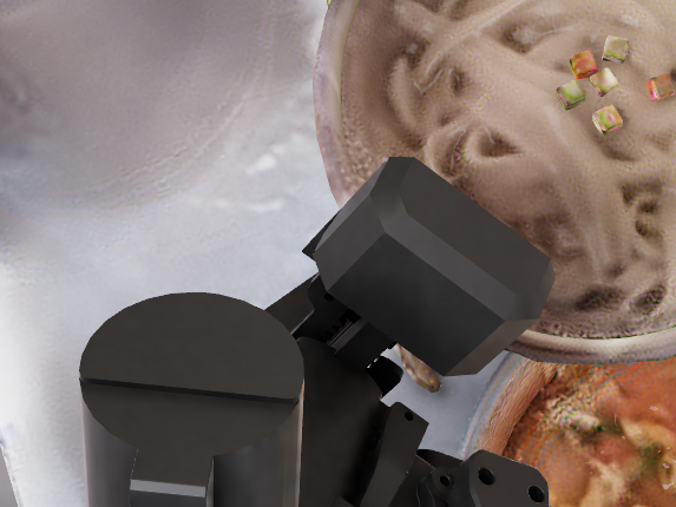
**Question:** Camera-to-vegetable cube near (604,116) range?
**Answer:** 72.7 centimetres.

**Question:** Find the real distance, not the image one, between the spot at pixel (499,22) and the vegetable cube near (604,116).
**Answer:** 5.4 centimetres.

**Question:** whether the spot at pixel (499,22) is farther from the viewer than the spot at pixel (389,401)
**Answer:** No.

